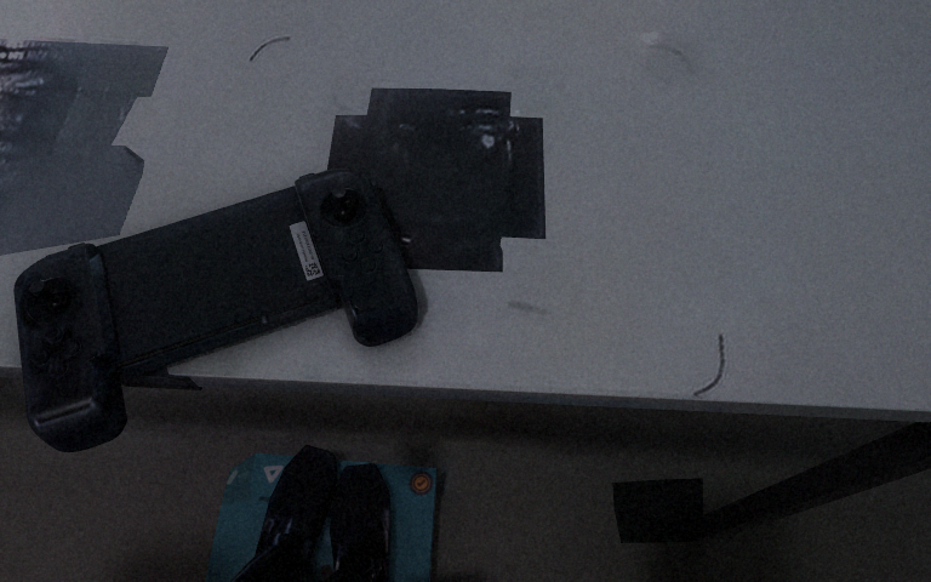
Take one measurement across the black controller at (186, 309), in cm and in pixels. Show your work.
Physical span ≈ 21.8 cm
Edges: (22, 368), (393, 235)
Apparent span = √((393 - 22)² + (368 - 235)²) = 394 px
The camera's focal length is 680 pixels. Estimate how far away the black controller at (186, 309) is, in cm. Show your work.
Distance from the camera = focal length × physical span / apparent span = 680 × 21.8 / 394 = 37.6 cm
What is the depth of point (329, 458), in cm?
106.8
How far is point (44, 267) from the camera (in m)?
0.40
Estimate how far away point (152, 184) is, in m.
0.46
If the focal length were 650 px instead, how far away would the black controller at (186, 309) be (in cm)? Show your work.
Distance from the camera = focal length × physical span / apparent span = 650 × 21.8 / 394 = 36.0 cm
